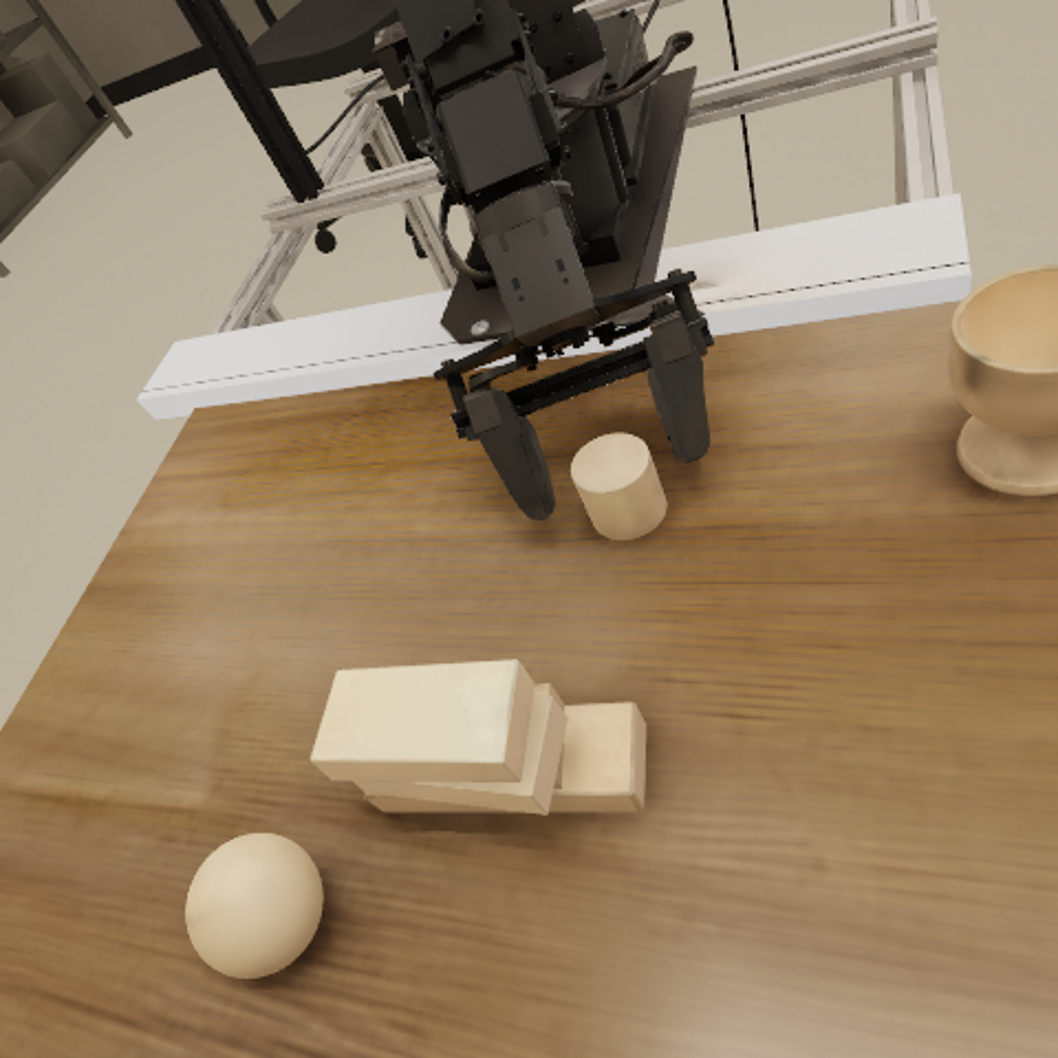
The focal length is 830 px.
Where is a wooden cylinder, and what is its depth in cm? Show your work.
Pixel: (607, 463)
Opposite edges: (598, 436), (642, 535)
Span in pixels = √((642 - 598)² + (535 - 436)²) = 108 px
Physical span ≈ 4.1 cm
Depth = focal length × physical span / span in pixels = 830 × 4.1 / 108 = 31.5 cm
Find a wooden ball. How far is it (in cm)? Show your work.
Pixel: (239, 891)
Opposite edges: (194, 875), (312, 935)
Span in pixels = √((312 - 194)² + (935 - 875)²) = 132 px
Physical span ≈ 4.0 cm
Depth = focal length × physical span / span in pixels = 830 × 4.0 / 132 = 25.2 cm
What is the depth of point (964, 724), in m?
0.233
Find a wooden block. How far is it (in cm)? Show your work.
Pixel: (353, 737)
Opposite edges: (322, 720), (529, 720)
Span in pixels = 529 - 322 = 207 px
Physical span ≈ 6.2 cm
Depth = focal length × physical span / span in pixels = 830 × 6.2 / 207 = 24.9 cm
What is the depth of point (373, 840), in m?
0.282
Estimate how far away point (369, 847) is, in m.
0.282
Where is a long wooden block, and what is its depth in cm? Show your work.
Pixel: (616, 737)
Opposite edges: (597, 703), (597, 813)
Span in pixels = 813 - 703 = 110 px
Physical span ≈ 3.3 cm
Depth = focal length × physical span / span in pixels = 830 × 3.3 / 110 = 24.9 cm
